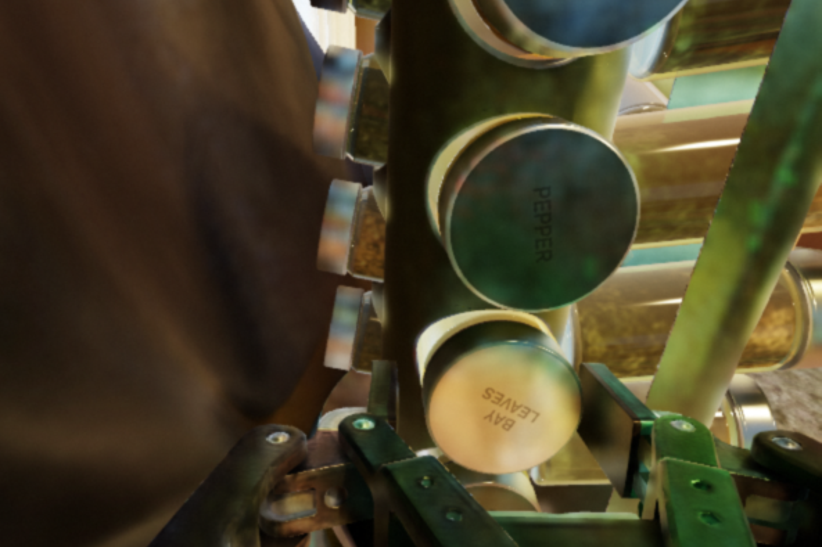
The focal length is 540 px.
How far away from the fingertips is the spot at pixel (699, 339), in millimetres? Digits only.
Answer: 70
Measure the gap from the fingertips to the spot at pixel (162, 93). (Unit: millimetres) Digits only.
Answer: 176
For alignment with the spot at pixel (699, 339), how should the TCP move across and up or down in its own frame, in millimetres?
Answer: 69 right / 13 up
